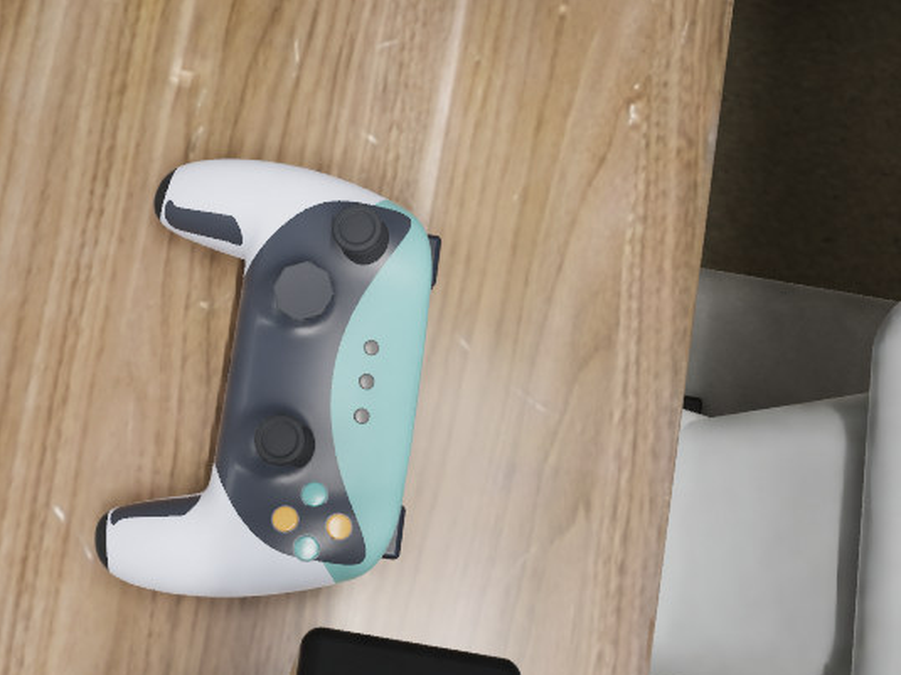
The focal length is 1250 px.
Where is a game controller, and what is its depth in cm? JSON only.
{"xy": [352, 411], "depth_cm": 42.3}
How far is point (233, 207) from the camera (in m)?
0.44
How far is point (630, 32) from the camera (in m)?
0.50
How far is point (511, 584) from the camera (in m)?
0.46
